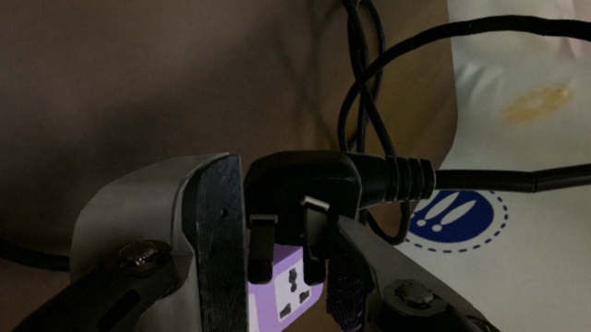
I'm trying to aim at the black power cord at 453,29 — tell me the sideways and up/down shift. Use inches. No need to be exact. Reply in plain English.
3 inches right and 2 inches up, then it's aligned.
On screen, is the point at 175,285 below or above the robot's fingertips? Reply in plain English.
The point at 175,285 appears below the robot's fingertips in the picture.
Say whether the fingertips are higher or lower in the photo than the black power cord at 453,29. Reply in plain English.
The fingertips are lower in the photo.
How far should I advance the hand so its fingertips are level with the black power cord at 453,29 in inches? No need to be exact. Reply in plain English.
I'd say 3 inches.
